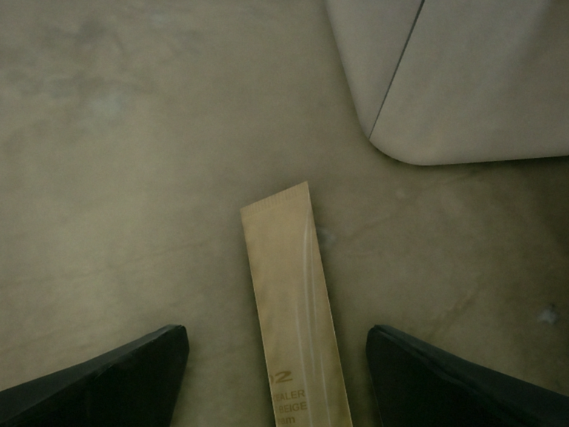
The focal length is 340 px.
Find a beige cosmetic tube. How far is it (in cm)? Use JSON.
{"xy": [287, 357], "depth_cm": 9.6}
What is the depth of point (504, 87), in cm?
10.4
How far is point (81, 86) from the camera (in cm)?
15.8
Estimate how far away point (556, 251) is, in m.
0.13
